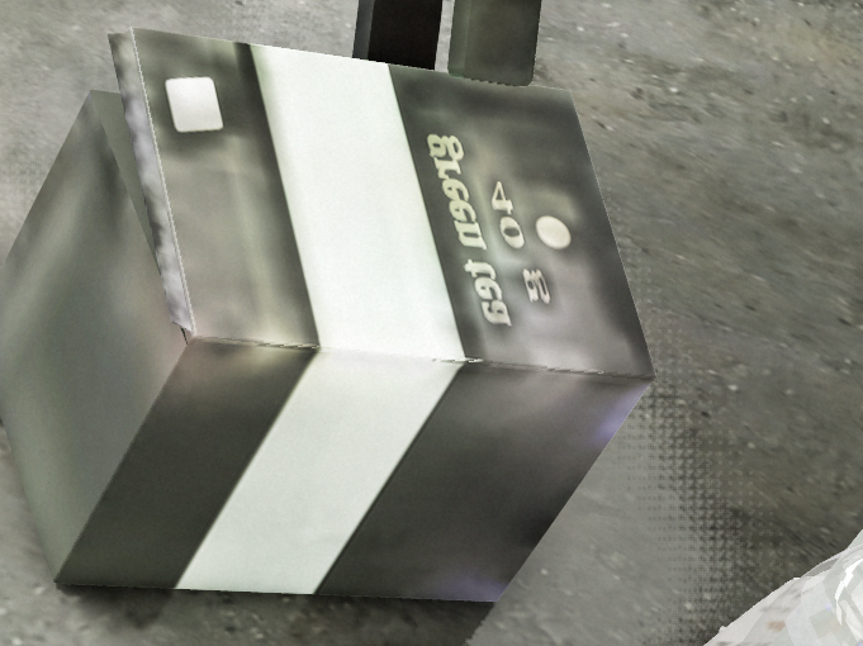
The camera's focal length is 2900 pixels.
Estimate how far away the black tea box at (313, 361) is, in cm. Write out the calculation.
True size: about 13.5 cm
Endpoints: (304, 593), (326, 54)
Size in the image = sqrt((326 - 304)^2 + (593 - 54)^2) = 539 px
Distance from the camera = focal length * true size / size in the image = 2900 * 13.5 / 539 = 72.6 cm
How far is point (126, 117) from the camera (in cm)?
67.2
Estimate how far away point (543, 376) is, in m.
0.694
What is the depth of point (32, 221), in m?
0.726
